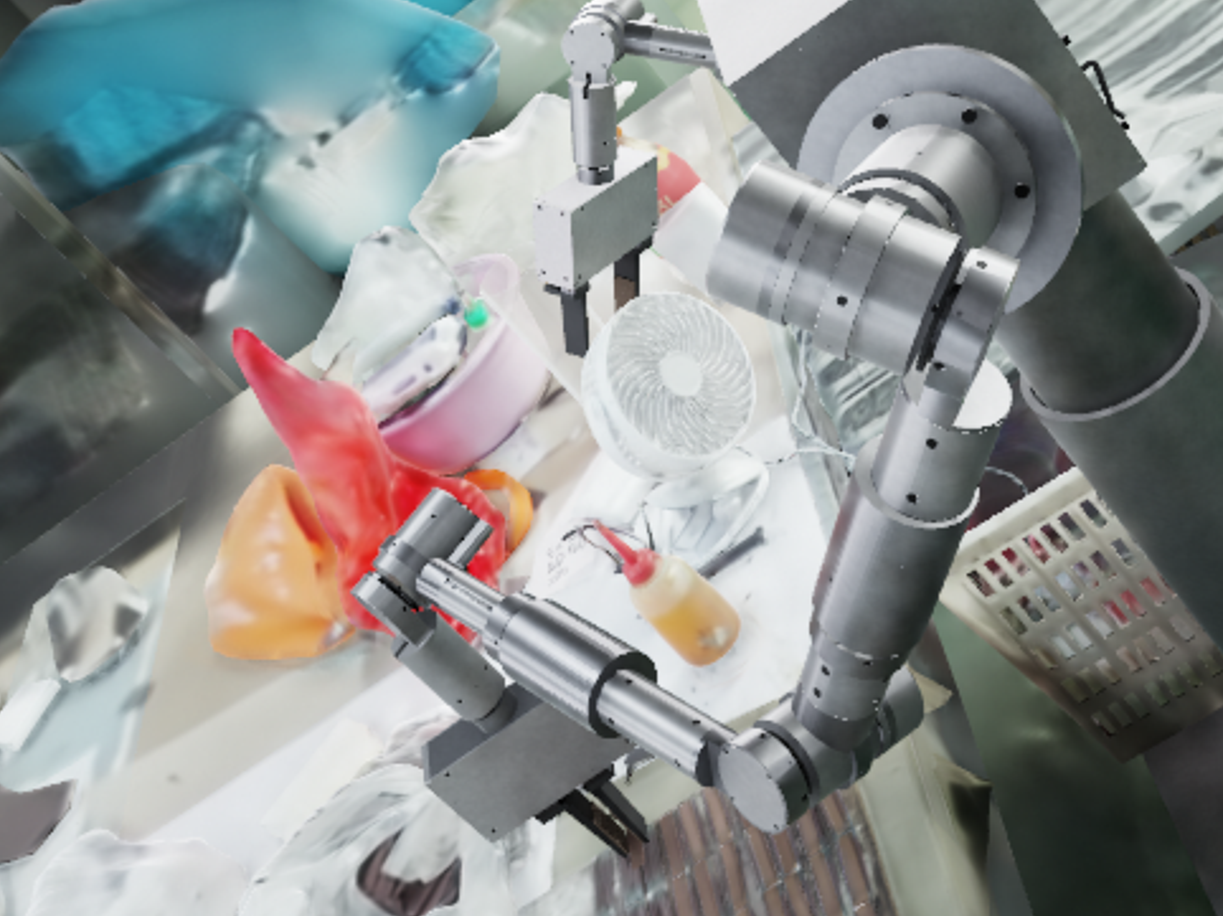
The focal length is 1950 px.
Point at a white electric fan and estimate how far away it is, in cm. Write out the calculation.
Position in the image: (658, 427)
Edges: (624, 307), (743, 530)
Size in pixels = √((743 − 624)² + (530 − 307)²) = 253 px
True size ≈ 23.4 cm
Depth = focal length × true size ÷ size in pixels = 1950 × 23.4 ÷ 253 = 180.4 cm
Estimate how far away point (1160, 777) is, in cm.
186.1
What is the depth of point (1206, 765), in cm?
183.8
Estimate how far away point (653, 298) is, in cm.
181.0
